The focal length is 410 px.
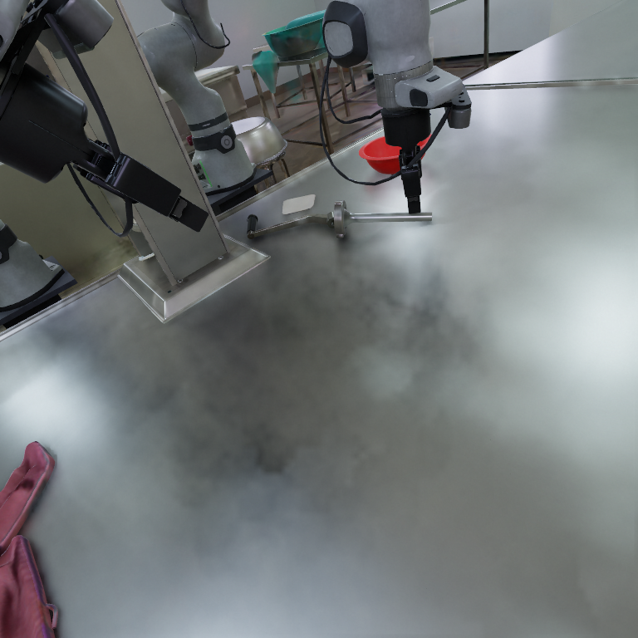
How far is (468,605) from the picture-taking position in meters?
0.316

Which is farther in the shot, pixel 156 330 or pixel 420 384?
pixel 156 330

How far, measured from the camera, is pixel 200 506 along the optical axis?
1.429ft

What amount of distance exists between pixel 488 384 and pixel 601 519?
16.2 centimetres

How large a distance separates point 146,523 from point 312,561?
0.190 meters

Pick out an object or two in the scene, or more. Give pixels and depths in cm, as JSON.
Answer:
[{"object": "crank handle", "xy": [287, 224], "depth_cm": 88.0}]

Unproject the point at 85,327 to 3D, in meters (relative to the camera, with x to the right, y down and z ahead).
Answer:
(-0.447, 0.017, 0.783)

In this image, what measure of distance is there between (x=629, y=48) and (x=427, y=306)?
1.379 meters

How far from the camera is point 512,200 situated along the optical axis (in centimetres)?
76.1

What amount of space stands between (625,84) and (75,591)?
4.972 feet

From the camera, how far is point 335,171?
109.6 centimetres

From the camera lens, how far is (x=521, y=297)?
559 millimetres

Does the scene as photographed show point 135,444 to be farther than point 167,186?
Yes

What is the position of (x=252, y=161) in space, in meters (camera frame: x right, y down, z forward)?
(-0.403, -0.960, 2.496)

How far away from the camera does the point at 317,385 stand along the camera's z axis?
0.526m

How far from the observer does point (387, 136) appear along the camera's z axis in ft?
2.194

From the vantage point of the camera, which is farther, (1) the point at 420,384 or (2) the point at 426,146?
(2) the point at 426,146

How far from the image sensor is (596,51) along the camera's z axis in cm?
136.1
